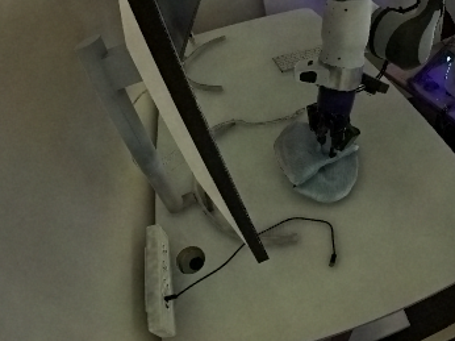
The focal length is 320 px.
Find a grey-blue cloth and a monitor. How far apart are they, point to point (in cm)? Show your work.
Grey-blue cloth: at (295, 146), depth ≈ 69.7 cm
Monitor: at (158, 62), depth ≈ 18.4 cm
Difference across the image ≈ 15.9 cm
Depth difference = 69.7 - 18.4 = 51.3 cm
Straight-line distance = √(difference across the image² + depth difference²) = √(15.9² + 51.3²) = 53.7 cm
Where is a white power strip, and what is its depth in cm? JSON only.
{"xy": [161, 277], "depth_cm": 51.5}
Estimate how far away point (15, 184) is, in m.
0.294
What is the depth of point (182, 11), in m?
0.915
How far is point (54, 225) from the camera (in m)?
0.351
